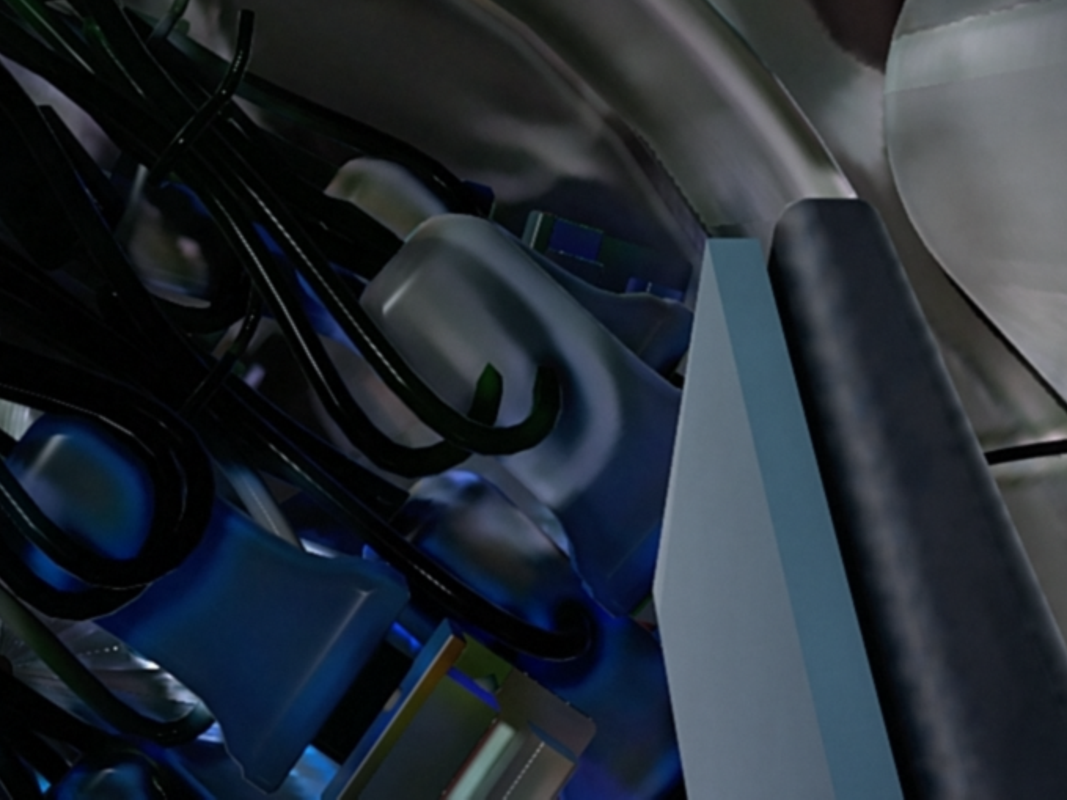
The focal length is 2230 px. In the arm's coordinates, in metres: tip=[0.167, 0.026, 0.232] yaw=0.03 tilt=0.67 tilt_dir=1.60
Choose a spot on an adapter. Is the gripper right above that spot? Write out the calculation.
Adapter: pixel (597, 404)
Where the gripper would land: (237, 267)
Error right in the image ~ 0.048 m
Error up in the image ~ -0.017 m
Image right, in the arm's axes = (cos(yaw), sin(yaw)) = (cos(0.03), sin(0.03)) = (1.000, 0.030)
Image up, in the arm's axes = (-sin(yaw), cos(yaw)) = (-0.030, 1.000)
Move = error right * image right + error up * image up = 0.048 * (1.000, 0.030) + (-0.017) * (-0.030, 1.000) = (0.049, -0.016) m
Target = tip + move = (0.167, 0.026) + (0.049, -0.016) = (0.216, 0.010) m
Distance to move = sqrt(0.049**2 + (-0.016)**2) = 0.052 m
Lined up (within 0.02 m)? 0.052 >= 0.02, so no
